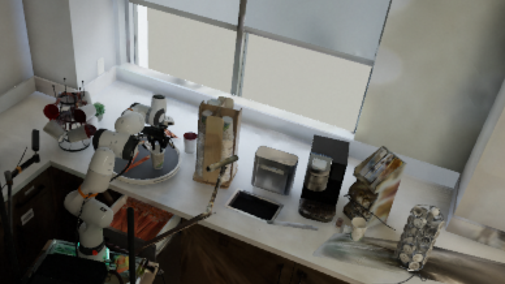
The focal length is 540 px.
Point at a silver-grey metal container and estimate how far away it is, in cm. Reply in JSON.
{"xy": [268, 160], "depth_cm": 297.0}
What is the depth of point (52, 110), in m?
3.151
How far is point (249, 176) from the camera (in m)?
3.185
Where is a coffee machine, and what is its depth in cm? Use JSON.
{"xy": [320, 184], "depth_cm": 278.4}
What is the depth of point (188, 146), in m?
3.270
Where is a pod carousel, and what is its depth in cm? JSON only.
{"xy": [409, 237], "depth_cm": 261.2}
